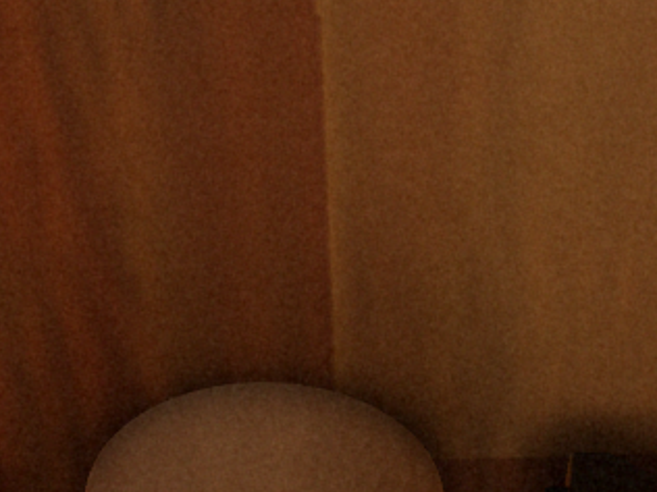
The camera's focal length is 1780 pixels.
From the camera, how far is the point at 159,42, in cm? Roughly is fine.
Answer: The distance between the lens and the point at 159,42 is 11 cm.
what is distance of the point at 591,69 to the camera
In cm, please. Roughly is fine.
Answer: From where the picture was taken, the point at 591,69 is about 12 cm away.
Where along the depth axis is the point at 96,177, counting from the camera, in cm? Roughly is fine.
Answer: Seen from the camera, the point at 96,177 lies at a depth of 12 cm.
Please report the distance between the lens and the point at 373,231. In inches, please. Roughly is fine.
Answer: The distance between the lens and the point at 373,231 is 5 in.
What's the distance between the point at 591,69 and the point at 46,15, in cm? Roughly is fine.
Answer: Measured point to point, the point at 591,69 and the point at 46,15 are 4 cm apart.
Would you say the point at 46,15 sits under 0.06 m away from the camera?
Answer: No
